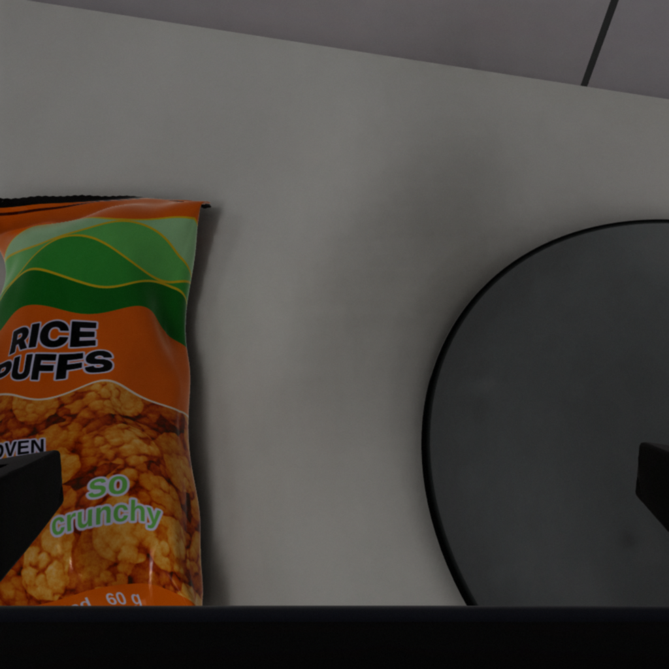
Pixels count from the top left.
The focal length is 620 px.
[INFO] the surface at (575, 120) depth estimate: 348 millimetres
[INFO] farther from camera (the surface at (248, 157) vs the surface at (558, 499)): the surface at (248, 157)
[INFO] the surface at (468, 660) depth value: 18 millimetres
